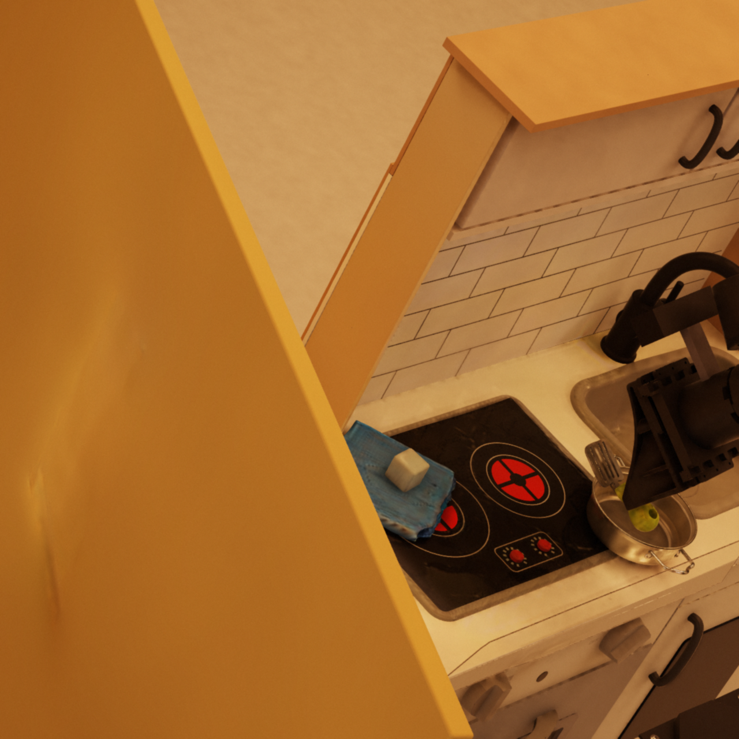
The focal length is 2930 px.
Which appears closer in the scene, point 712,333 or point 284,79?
point 712,333

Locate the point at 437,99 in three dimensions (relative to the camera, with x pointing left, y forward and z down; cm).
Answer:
(-5.3, 225.7, -20.9)

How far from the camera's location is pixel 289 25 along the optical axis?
432.7 centimetres

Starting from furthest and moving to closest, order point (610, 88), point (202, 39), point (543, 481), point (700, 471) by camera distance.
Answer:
1. point (202, 39)
2. point (543, 481)
3. point (700, 471)
4. point (610, 88)

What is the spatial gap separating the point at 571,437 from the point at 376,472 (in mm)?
249

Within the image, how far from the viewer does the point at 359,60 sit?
433.3 cm

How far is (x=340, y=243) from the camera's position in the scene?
3.963 metres

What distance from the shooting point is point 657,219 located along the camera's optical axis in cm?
270.3

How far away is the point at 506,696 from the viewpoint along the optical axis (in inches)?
95.84

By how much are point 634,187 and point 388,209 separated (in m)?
0.243

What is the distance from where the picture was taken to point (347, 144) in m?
4.152

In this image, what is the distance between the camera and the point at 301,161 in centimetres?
407.2

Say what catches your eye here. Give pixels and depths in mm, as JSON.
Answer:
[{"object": "oven knob", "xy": [636, 637], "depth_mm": 2567}, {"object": "spatula", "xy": [607, 478], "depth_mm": 2504}, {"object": "cube", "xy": [409, 461], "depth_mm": 2474}]

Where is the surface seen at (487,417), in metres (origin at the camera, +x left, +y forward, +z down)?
(-0.106, 2.621, 0.043)

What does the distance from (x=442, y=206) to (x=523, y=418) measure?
1.371 ft

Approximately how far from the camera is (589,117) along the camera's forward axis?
222.3 cm

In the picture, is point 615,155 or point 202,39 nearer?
point 615,155

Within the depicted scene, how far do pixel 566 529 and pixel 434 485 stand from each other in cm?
13.0
